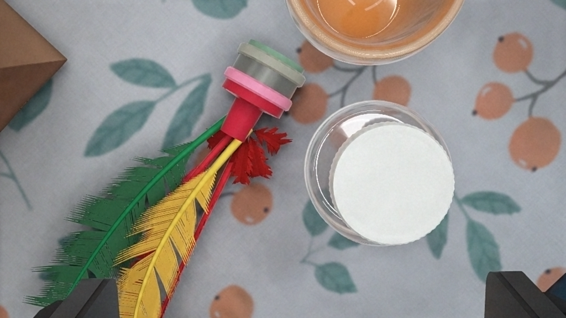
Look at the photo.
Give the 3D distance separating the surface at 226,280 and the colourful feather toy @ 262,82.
116 mm
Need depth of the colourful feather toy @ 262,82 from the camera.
307 mm
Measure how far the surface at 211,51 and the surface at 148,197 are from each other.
86 mm
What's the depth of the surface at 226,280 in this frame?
352 mm
